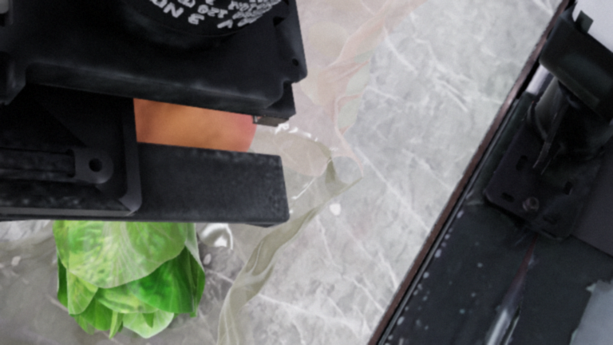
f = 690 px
**Report the point-to-point distance between the surface at 10,206 and the surface at 42,180. Answer in cm. Leave out the unit.**
1.0

**Need the farther of the surface at 42,180 and the surface at 468,232 from the camera.**
surface at 468,232

**How far does the surface at 520,77 lie from the point of view of this shot (cm)? Leave out the unit.**
62.6

